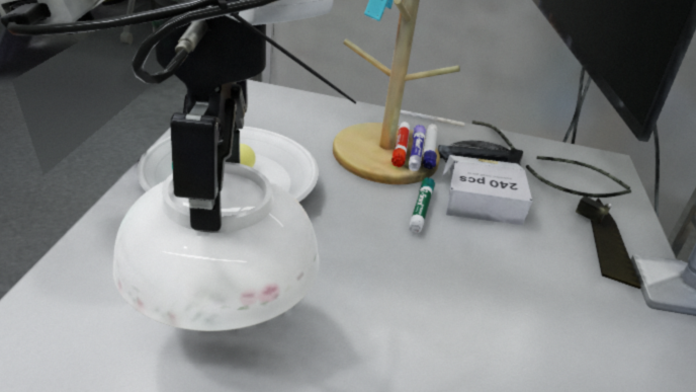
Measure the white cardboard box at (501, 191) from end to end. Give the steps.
Physical size ≈ 11.4 cm
Edge pixels: (450, 185), (530, 195)
Size in pixels = √((530 - 450)² + (195 - 185)²) = 81 px
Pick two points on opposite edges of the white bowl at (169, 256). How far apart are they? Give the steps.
Physical size ≈ 16.3 cm
Edge pixels: (113, 270), (313, 228)
Size in pixels = √((313 - 113)² + (270 - 228)²) = 204 px
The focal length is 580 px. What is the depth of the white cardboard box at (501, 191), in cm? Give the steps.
Depth = focal length × physical size / size in pixels = 580 × 11.4 / 81 = 81.6 cm
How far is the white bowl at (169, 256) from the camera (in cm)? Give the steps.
Depth = focal length × physical size / size in pixels = 580 × 16.3 / 204 = 46.3 cm
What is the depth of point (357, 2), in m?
1.490
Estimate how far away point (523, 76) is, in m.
1.558
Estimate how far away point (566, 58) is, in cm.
151.8
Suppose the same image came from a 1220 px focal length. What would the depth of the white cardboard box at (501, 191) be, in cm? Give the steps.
Depth = focal length × physical size / size in pixels = 1220 × 11.4 / 81 = 171.7 cm
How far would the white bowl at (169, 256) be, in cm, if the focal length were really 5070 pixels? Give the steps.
Depth = focal length × physical size / size in pixels = 5070 × 16.3 / 204 = 405.1 cm
